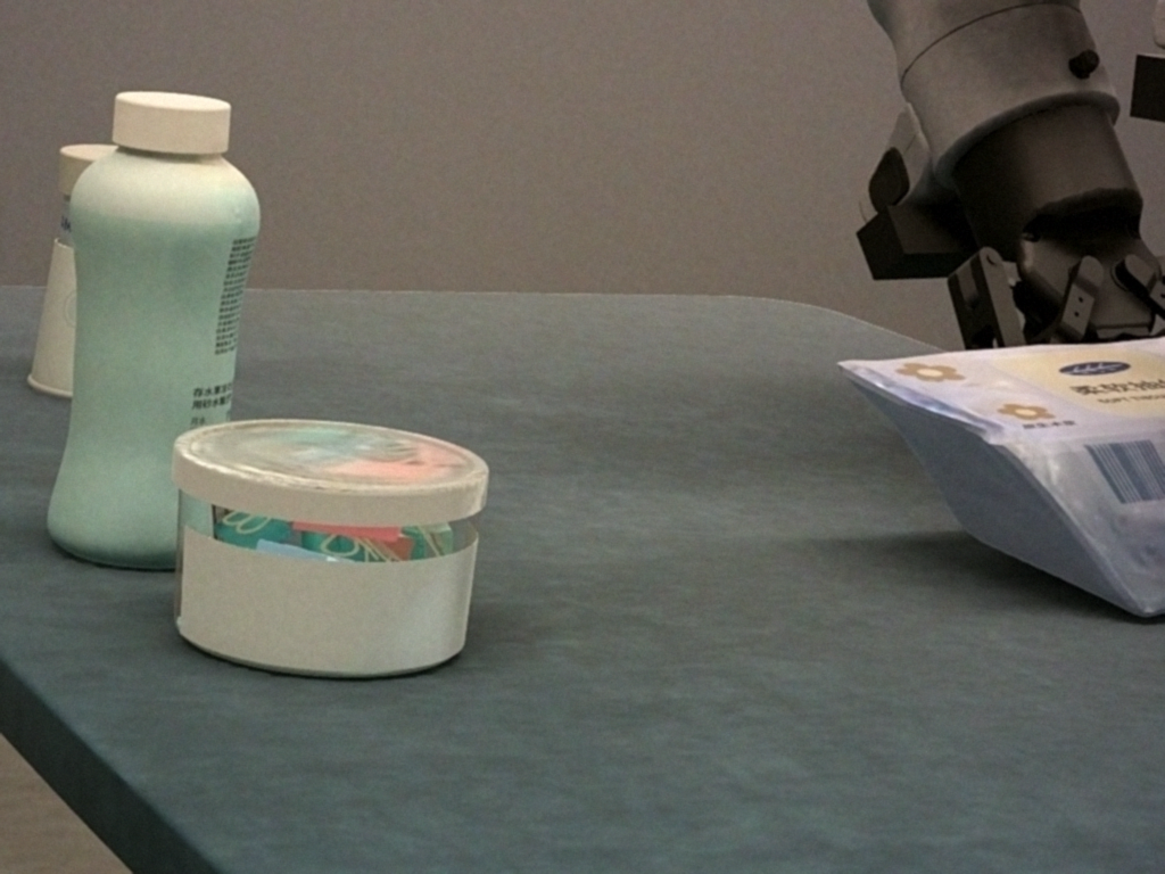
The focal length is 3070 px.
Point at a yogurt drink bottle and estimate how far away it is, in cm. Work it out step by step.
Position in the image: (157, 365)
Endpoints: (132, 566), (170, 152)
Span in the image = sqrt((170 - 132)**2 + (566 - 152)**2) = 416 px
Actual span ~ 14.8 cm
Depth = focal length * actual span / span in the image = 3070 * 14.8 / 416 = 109.2 cm
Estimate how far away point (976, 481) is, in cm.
120.0
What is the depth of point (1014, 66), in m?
1.34
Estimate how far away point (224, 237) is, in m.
1.09
